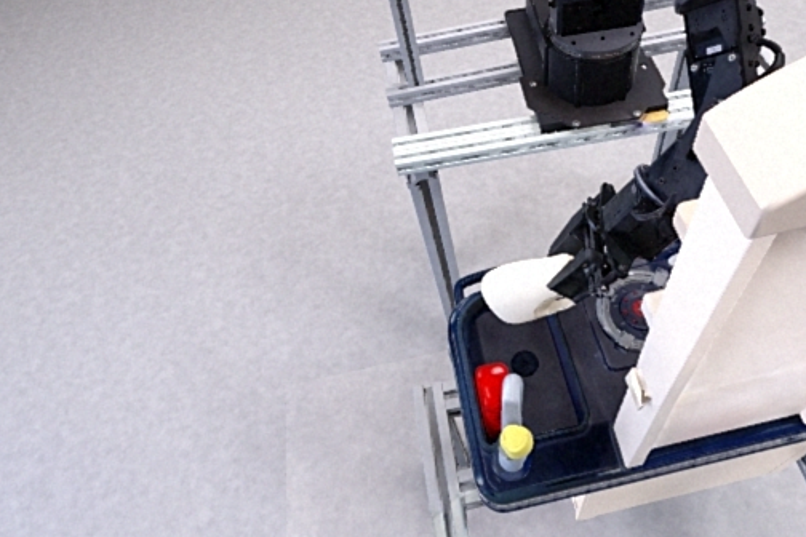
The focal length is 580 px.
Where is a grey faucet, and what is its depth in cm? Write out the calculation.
Pixel: (512, 433)
Edge pixels: (515, 373), (515, 471)
Size in pixels = 471 − 373 = 98 px
True size ≈ 7.1 cm
Depth = focal length × true size / size in pixels = 580 × 7.1 / 98 = 42.0 cm
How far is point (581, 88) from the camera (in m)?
0.62
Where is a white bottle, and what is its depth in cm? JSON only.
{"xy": [507, 299], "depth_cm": 46.3}
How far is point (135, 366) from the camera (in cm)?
111.4
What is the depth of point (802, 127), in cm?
17.9
